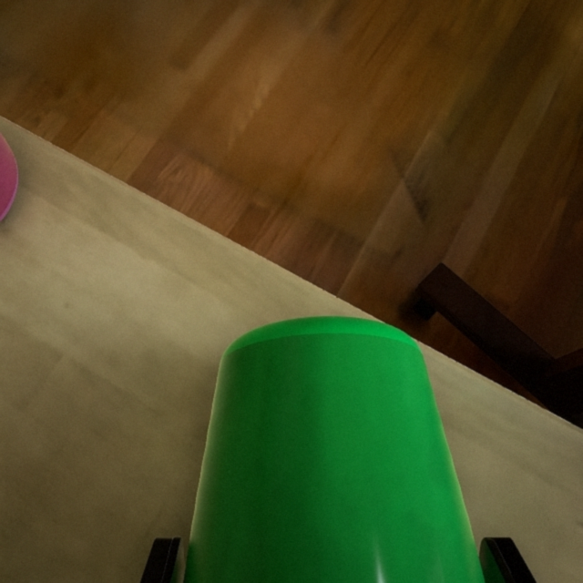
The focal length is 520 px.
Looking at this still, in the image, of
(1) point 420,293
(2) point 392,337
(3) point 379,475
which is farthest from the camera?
(1) point 420,293

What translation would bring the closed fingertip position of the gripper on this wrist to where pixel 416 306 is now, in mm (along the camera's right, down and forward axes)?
(252, -36, 950)

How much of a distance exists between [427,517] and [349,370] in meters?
0.03

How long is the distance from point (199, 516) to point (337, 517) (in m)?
0.04

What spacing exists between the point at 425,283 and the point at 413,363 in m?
0.94

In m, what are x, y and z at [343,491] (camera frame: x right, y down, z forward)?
(0.010, 0.040, 0.105)

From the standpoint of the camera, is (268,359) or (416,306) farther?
(416,306)

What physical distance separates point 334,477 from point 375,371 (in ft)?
0.09

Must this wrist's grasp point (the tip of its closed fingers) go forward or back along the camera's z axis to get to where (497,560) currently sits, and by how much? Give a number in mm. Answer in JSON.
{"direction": "back", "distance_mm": 21}

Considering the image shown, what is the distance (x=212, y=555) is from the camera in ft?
0.36

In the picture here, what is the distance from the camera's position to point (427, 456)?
0.380 ft

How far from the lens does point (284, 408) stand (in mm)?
116

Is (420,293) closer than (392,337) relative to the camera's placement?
No

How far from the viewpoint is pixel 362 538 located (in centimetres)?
10.0

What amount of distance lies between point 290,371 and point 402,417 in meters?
0.03

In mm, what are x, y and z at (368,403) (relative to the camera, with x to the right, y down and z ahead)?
(17, 25, 116)

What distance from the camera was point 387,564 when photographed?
99mm

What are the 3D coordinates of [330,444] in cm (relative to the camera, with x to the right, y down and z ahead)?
(0.8, 3.2, 11.0)

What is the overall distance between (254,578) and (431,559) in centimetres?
3.5

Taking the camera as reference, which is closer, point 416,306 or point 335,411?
point 335,411

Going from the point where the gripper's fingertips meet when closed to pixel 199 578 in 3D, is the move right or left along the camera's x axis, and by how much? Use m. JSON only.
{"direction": "left", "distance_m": 0.029}

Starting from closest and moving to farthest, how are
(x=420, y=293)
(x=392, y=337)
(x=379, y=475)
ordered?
(x=379, y=475)
(x=392, y=337)
(x=420, y=293)

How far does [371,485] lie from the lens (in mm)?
106

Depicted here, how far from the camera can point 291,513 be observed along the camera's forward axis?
0.10m

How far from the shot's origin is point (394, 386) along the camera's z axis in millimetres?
121

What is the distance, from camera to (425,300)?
1056 millimetres

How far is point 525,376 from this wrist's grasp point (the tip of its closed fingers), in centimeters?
94.0
